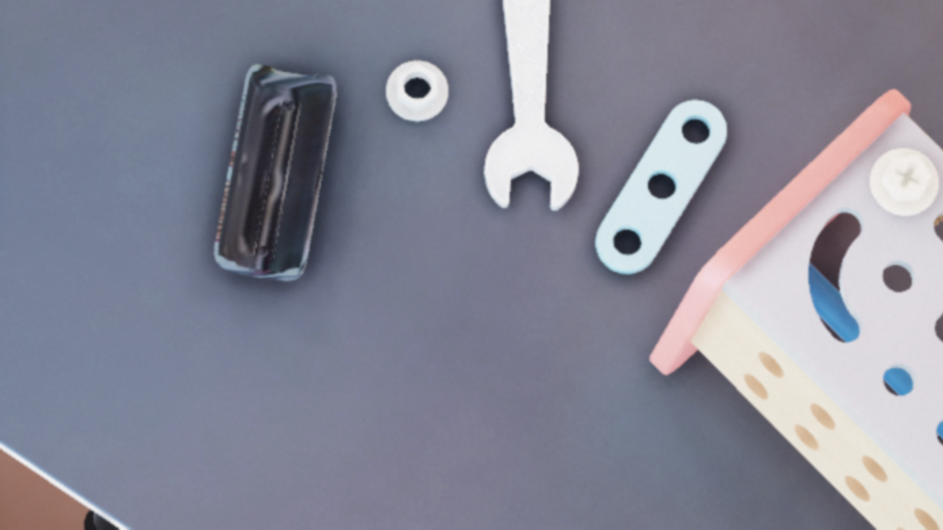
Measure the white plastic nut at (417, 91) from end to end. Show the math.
True size ≈ 3.3 cm
Endpoints: (385, 91), (448, 91)
Apparent size = 448 - 385 = 63 px
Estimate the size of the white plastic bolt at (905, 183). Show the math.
True size ≈ 3.3 cm
Endpoints: (879, 157), (928, 206)
Apparent size = √((928 - 879)² + (206 - 157)²) = 69 px
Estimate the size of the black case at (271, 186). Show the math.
True size ≈ 11.0 cm
Endpoints: (256, 277), (292, 73)
Apparent size = √((292 - 256)² + (277 - 73)²) = 207 px
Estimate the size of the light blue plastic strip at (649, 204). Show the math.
True size ≈ 10.3 cm
Endpoints: (610, 268), (712, 104)
Apparent size = √((712 - 610)² + (268 - 104)²) = 193 px
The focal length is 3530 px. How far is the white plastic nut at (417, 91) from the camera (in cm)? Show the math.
Depth = focal length × true size / apparent size = 3530 × 3.3 / 63 = 184.9 cm
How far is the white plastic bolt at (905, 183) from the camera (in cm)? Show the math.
Depth = focal length × true size / apparent size = 3530 × 3.3 / 69 = 168.8 cm
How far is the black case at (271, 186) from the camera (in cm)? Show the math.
Depth = focal length × true size / apparent size = 3530 × 11.0 / 207 = 187.6 cm
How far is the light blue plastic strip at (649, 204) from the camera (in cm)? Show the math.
Depth = focal length × true size / apparent size = 3530 × 10.3 / 193 = 188.4 cm
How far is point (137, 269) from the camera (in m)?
1.820
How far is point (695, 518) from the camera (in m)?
1.792
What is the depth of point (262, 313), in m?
1.816
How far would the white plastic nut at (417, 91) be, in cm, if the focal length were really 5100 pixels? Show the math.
Depth = focal length × true size / apparent size = 5100 × 3.3 / 63 = 267.1 cm
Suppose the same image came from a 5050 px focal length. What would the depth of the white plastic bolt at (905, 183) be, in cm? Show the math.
Depth = focal length × true size / apparent size = 5050 × 3.3 / 69 = 241.5 cm
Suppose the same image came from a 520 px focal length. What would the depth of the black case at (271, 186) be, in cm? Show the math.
Depth = focal length × true size / apparent size = 520 × 11.0 / 207 = 27.6 cm
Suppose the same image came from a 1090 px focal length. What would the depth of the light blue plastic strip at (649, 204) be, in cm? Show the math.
Depth = focal length × true size / apparent size = 1090 × 10.3 / 193 = 58.2 cm
